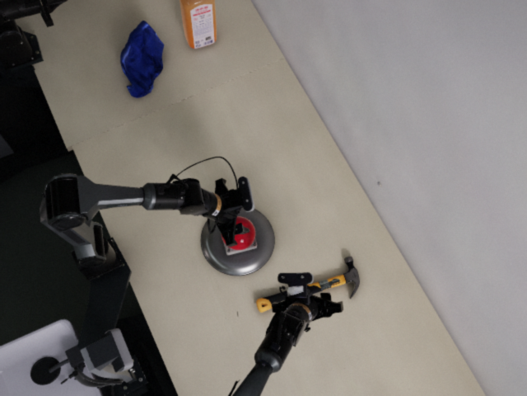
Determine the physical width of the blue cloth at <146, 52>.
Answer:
around 0.13 metres
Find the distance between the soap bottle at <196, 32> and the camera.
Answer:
around 1.81 metres
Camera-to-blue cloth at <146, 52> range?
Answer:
around 1.82 metres
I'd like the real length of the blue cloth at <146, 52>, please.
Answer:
around 0.19 metres
